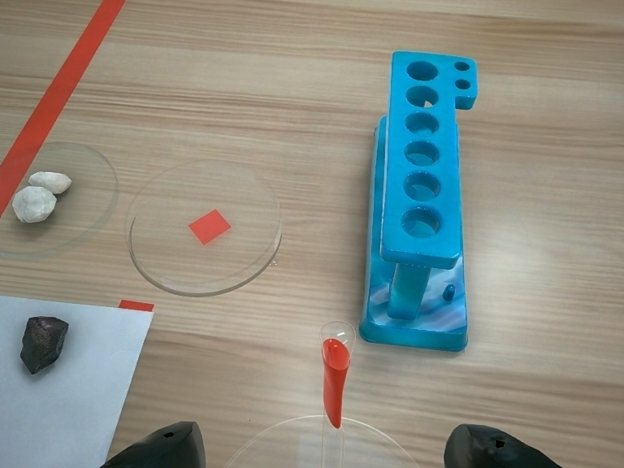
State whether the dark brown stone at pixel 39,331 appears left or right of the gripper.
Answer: left
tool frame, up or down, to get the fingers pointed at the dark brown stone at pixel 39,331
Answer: down
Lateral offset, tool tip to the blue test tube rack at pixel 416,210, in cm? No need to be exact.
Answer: right 5 cm
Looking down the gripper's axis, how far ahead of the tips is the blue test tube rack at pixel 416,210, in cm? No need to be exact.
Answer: around 15 cm
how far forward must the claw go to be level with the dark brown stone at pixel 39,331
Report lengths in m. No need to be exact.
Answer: around 0.14 m
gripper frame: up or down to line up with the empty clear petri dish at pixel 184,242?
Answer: down
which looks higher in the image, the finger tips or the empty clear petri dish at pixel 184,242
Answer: the empty clear petri dish at pixel 184,242
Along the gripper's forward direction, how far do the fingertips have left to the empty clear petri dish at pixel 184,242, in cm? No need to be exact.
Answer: around 21 cm
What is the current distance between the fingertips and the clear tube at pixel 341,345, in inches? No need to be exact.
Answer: around 1 in
